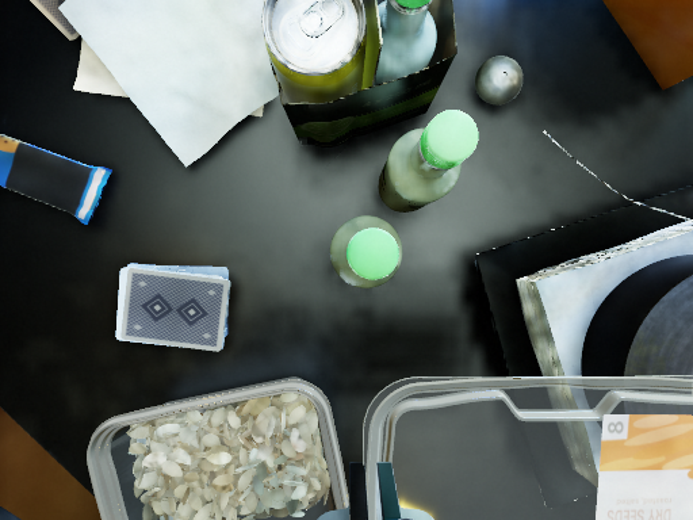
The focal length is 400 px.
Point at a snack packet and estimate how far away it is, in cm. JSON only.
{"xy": [22, 160], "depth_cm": 34.1}
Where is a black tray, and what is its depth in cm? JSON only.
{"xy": [630, 221], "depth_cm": 32.0}
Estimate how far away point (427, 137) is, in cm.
19.1
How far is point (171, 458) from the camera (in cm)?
31.8
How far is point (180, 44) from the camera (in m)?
0.341
